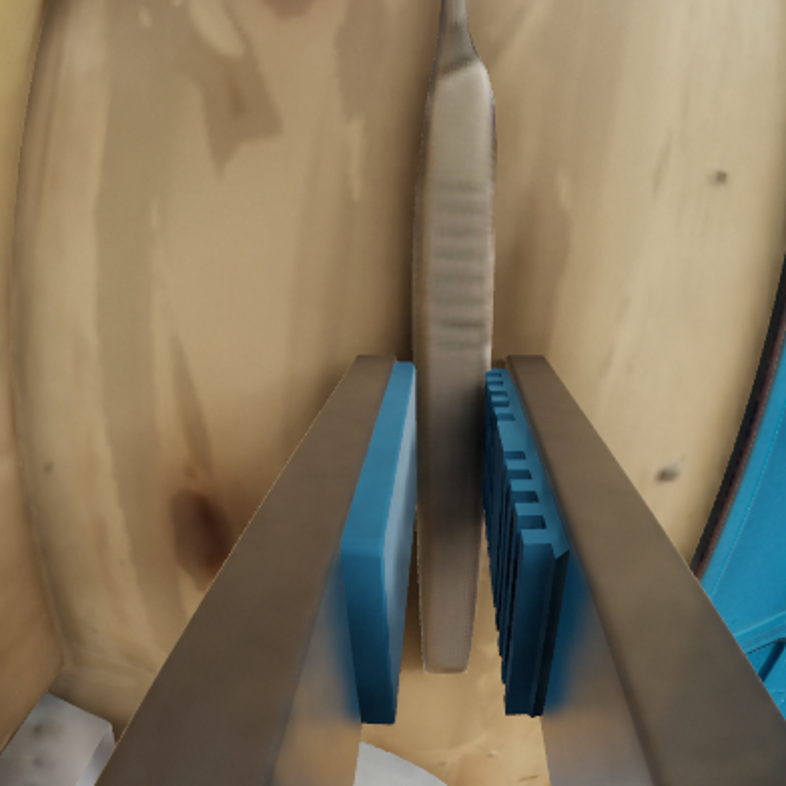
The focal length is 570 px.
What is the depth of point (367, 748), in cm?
10.5
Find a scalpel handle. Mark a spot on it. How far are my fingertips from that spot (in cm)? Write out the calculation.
Where the fingertips would meet: pixel (450, 428), depth ≈ 8.5 cm
Scalpel handle: pixel (450, 578), depth ≈ 8.8 cm
Forward = object depth − fingertip depth = 8.8 − 8.5 = 0.3 cm
Right of the fingertips ≈ 0.0 cm
Down from the fingertips ≈ 2.6 cm
Straight-line distance = √(forward² + right² + down²) = √(0.3² + 0.0² + 2.6²) = 2.6 cm
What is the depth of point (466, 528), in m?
0.086
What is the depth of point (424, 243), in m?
0.075
